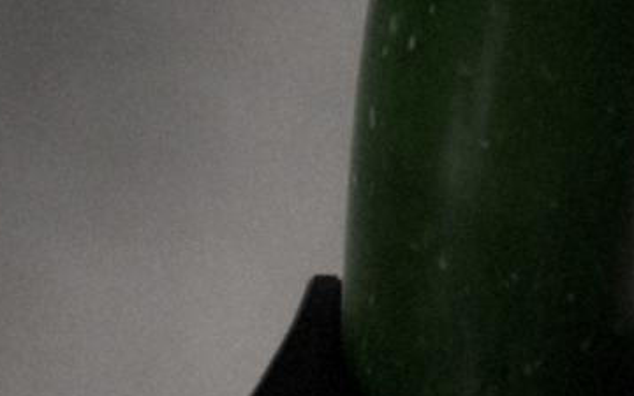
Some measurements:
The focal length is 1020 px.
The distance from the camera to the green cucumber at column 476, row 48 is 10.5 cm.
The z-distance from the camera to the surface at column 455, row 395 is 11.5 cm.
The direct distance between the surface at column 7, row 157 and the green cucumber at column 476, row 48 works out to 15.2 cm.
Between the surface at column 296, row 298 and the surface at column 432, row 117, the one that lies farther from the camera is the surface at column 296, row 298.
